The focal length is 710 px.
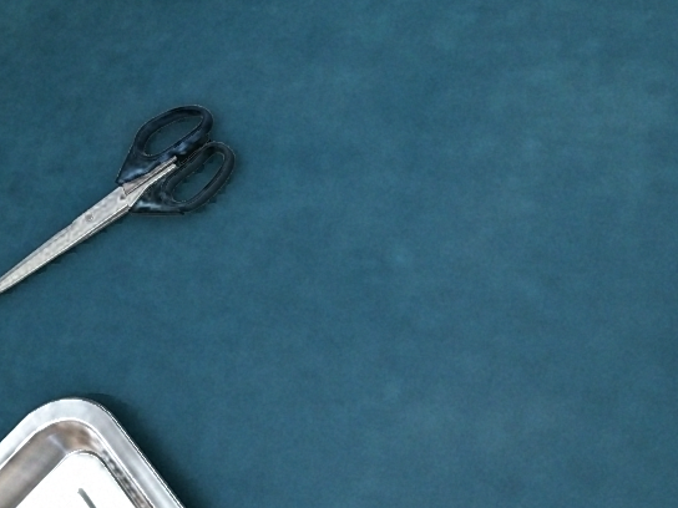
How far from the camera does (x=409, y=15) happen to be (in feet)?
1.295

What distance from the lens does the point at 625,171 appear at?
1.102ft

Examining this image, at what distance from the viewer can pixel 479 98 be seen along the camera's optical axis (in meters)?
0.367

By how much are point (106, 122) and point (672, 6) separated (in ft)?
1.047

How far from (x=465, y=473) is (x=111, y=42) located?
13.15 inches

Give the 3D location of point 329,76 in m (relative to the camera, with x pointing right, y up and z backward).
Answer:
(-0.005, 0.100, -0.396)

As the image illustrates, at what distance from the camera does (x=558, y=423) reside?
308mm

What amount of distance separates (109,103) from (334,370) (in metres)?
0.222

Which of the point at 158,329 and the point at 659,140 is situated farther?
the point at 158,329

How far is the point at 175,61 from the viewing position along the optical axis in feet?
1.404

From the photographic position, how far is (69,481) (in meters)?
0.356

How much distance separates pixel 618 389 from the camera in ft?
1.006

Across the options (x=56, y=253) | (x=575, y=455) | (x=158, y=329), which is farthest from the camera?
(x=56, y=253)

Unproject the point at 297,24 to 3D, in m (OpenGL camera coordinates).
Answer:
(-0.025, 0.135, -0.413)

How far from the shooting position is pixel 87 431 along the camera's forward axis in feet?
1.135

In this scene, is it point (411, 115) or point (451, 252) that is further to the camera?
point (411, 115)

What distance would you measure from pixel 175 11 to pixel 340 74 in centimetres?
12.5
